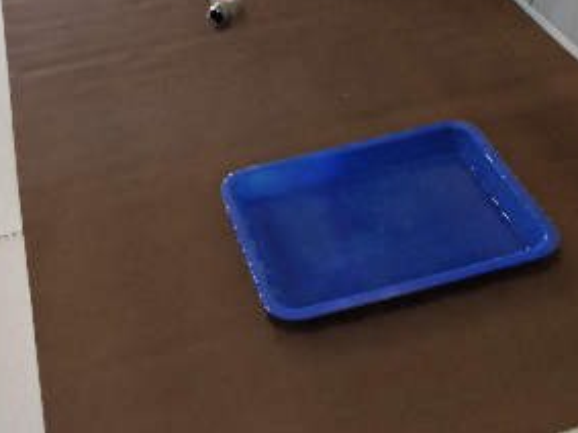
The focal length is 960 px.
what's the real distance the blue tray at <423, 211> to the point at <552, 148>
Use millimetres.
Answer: Approximately 205mm.
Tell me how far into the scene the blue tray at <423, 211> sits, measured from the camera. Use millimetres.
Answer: Approximately 1140mm.
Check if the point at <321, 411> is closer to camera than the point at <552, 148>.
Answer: Yes.
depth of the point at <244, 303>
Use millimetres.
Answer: Approximately 1050mm.
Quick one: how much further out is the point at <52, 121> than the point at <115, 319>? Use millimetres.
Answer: Approximately 312mm.
